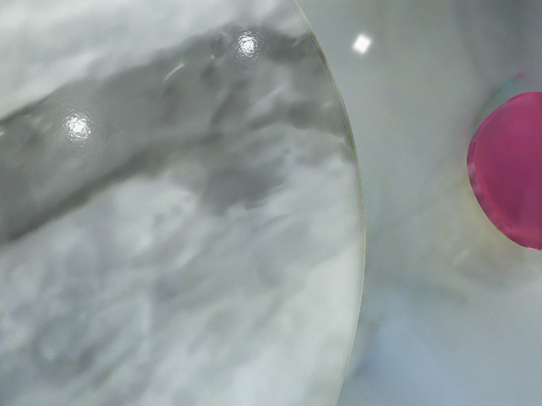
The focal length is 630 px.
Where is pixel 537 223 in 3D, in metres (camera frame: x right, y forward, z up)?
(0.348, 0.827, -0.027)

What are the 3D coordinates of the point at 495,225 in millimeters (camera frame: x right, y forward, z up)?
(292, 823, -29)

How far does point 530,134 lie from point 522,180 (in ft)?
0.240

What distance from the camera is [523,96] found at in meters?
0.893

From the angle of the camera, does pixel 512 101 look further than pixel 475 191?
Yes

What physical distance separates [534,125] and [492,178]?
0.113m

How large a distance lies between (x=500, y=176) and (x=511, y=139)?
0.060 m

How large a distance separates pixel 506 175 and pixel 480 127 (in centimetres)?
7.6

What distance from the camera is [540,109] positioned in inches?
35.10

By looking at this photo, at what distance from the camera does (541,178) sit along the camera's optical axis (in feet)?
2.797

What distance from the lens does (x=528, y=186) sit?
0.844 meters

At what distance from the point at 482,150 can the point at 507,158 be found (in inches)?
1.45

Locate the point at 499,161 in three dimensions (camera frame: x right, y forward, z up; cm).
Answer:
(30.6, 84.9, 5.5)

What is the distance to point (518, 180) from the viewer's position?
844 mm

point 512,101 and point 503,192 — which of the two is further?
point 512,101

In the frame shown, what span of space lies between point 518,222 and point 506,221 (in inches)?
0.66

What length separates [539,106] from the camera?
2.930 ft

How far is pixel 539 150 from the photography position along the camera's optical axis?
0.867 m

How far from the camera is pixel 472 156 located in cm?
84.5

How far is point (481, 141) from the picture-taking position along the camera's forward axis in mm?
854
